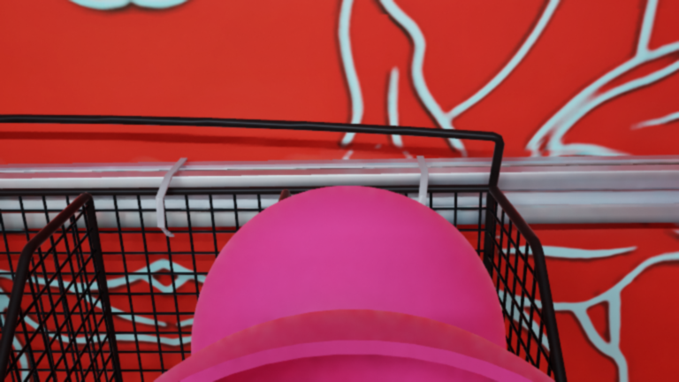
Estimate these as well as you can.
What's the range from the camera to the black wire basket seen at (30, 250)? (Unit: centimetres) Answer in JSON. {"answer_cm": 28.0}
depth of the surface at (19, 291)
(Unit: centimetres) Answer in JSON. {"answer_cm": 27.1}
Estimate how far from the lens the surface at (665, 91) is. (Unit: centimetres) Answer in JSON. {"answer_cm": 36.1}
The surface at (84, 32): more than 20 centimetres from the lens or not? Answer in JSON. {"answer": true}
